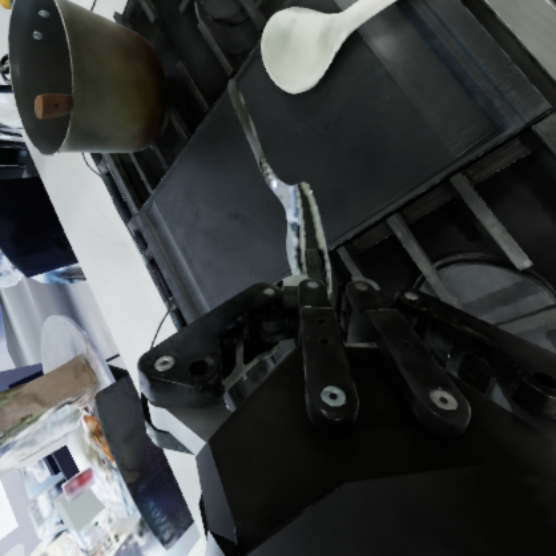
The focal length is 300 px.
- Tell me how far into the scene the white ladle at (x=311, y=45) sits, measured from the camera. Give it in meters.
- Around 0.263 m
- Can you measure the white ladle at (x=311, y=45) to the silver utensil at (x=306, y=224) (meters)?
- Around 0.211 m
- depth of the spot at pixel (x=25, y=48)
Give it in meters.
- Around 0.359 m
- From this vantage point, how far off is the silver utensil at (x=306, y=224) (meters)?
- Around 0.181 m
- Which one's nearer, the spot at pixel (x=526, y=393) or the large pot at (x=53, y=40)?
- The spot at pixel (x=526, y=393)
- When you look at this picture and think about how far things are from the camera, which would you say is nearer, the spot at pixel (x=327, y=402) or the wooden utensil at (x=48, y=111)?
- The spot at pixel (x=327, y=402)
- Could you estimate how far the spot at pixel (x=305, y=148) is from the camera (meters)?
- Around 0.302 m
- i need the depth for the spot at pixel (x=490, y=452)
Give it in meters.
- Around 0.072 m
